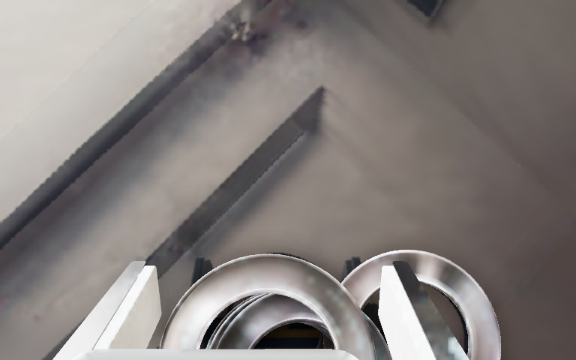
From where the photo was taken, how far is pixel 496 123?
0.565 ft

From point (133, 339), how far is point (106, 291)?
6.6 centimetres

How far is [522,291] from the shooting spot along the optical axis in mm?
161

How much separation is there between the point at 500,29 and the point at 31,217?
210 mm

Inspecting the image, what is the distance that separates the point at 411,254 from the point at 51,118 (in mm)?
156

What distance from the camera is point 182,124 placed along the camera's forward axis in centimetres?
17.3

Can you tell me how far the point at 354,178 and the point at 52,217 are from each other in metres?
0.12

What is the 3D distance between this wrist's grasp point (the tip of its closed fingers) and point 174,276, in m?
0.05

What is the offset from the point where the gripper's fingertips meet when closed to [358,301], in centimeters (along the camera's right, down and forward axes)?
(3.2, 1.3, 3.4)

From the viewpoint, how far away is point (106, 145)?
6.75 inches

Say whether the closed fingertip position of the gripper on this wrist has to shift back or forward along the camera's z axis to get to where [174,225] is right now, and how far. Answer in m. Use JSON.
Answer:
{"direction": "forward", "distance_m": 0.041}

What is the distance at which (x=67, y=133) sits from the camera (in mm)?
172

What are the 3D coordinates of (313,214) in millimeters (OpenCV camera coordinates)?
(10, 14, 166)

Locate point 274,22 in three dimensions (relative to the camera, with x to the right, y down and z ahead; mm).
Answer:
(-6, -68, 180)

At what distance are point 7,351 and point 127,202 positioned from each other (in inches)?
2.77

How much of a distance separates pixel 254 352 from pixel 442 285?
0.14m

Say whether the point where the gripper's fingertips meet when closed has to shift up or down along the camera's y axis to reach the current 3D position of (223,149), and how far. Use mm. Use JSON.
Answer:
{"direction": "up", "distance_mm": 45}

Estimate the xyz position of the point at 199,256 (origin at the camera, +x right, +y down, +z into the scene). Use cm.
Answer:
(-3.5, 3.0, 16.4)

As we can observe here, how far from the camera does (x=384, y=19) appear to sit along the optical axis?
18.0 cm

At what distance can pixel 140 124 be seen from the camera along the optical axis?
0.17 m

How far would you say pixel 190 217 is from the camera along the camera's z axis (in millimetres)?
166

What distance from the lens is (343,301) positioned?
0.13 metres
